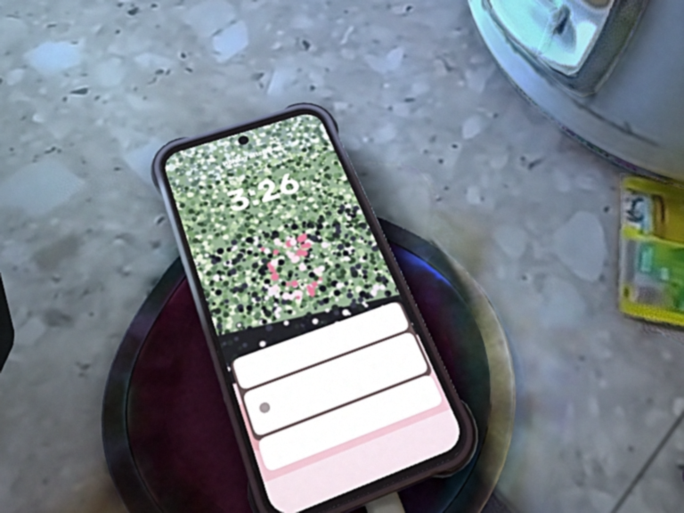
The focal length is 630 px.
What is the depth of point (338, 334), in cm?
24.2
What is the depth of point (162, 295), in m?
0.258
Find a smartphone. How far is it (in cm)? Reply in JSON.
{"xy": [305, 424], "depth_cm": 22.8}
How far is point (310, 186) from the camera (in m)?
0.270
